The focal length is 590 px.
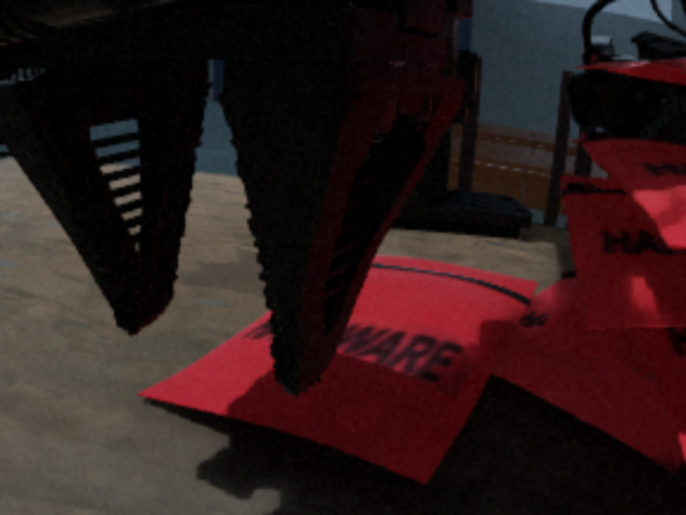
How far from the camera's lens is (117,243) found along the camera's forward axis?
0.143 meters

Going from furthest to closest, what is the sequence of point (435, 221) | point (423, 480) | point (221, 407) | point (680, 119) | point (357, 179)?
point (435, 221)
point (680, 119)
point (221, 407)
point (423, 480)
point (357, 179)

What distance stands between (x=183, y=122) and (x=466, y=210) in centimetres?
32.5

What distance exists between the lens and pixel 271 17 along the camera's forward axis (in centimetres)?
8.0

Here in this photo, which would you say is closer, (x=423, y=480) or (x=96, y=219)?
(x=96, y=219)

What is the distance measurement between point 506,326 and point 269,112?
0.660ft

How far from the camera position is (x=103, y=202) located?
139 millimetres

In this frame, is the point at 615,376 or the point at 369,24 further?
the point at 615,376

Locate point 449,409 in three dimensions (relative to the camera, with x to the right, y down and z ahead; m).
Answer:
(0.039, 0.052, 0.199)

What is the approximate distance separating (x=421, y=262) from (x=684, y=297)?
0.229m

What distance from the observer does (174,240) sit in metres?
0.164

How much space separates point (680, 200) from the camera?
11.9 centimetres

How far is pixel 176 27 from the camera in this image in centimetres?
8.7

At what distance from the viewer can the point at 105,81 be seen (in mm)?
133

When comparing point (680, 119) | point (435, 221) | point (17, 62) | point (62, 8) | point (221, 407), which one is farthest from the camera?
point (435, 221)

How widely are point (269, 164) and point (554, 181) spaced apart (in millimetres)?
1324

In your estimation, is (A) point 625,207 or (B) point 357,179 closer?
(B) point 357,179

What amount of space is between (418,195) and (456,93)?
32.2 centimetres

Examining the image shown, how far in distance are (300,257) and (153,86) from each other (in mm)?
78

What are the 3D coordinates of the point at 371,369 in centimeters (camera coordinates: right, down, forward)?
(1.1, 4.1, 21.8)

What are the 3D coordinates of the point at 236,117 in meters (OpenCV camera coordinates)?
(-0.016, -0.022, 0.089)

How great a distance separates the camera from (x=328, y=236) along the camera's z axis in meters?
0.103

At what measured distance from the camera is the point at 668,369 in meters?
0.149
